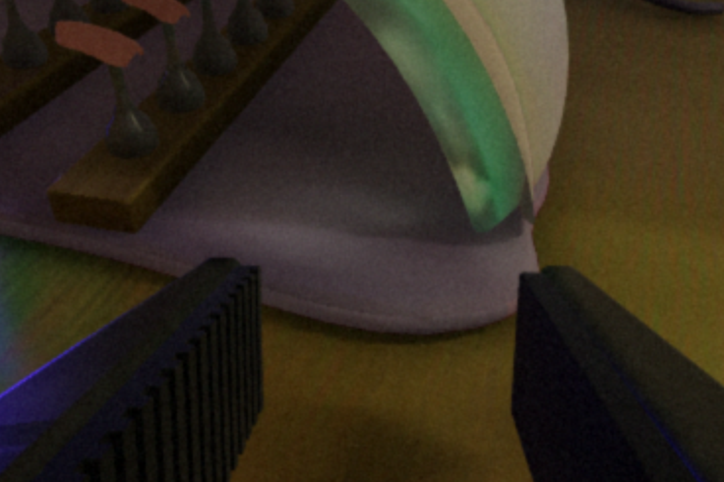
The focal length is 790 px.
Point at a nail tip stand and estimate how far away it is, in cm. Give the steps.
Pixel: (128, 128)
Endpoints: (89, 23), (149, 153)
Span in pixels = sqrt((149 - 89)^2 + (153 - 23)^2) = 143 px
Actual span: about 2.6 cm
Depth = focal length * actual span / span in pixels = 790 * 2.6 / 143 = 14.4 cm
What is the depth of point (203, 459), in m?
0.077
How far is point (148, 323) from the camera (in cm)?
7.6
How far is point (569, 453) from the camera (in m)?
0.071
